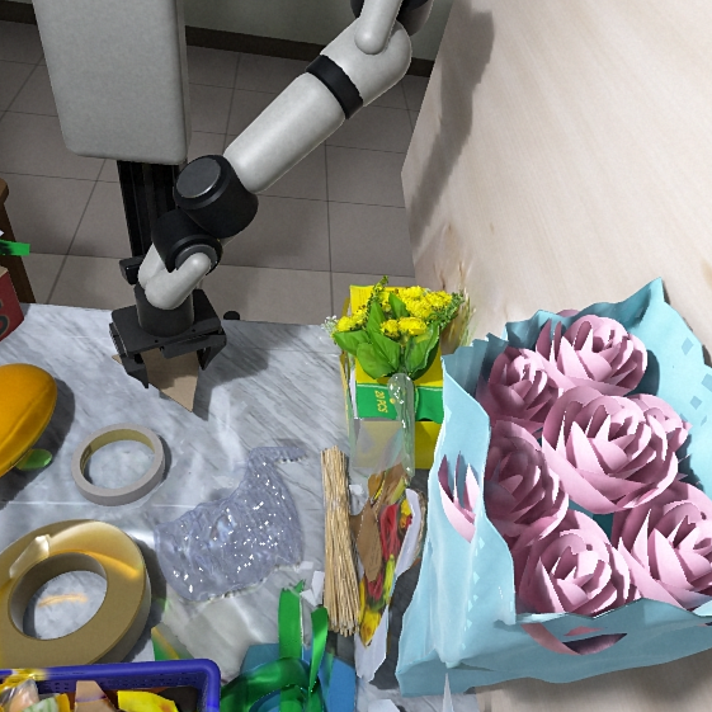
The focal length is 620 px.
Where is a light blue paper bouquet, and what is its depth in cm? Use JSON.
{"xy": [666, 548], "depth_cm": 28.0}
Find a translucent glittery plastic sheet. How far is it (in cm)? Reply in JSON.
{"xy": [234, 561], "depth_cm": 64.4}
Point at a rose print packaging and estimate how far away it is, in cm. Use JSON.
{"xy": [391, 538], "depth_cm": 61.5}
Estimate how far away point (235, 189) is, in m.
0.591
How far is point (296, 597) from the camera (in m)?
0.646
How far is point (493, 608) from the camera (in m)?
0.292
